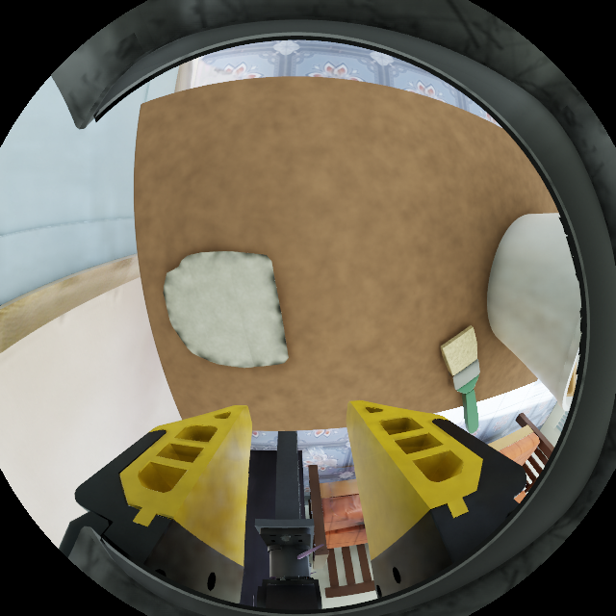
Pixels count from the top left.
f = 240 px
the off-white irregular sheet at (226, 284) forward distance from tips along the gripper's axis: 4.6 in
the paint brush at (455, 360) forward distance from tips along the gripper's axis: 4.3 in
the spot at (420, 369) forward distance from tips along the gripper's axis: 4.7 in
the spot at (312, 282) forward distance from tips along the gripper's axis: 4.7 in
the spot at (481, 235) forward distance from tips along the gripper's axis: 4.8 in
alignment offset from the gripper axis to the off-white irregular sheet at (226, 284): left by 2.2 in and up by 0.9 in
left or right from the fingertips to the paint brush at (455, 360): right
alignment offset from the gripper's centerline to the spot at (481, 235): right by 7.3 in and up by 2.9 in
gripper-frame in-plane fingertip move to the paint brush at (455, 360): right by 6.7 in and down by 2.4 in
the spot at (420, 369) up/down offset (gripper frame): down by 2.9 in
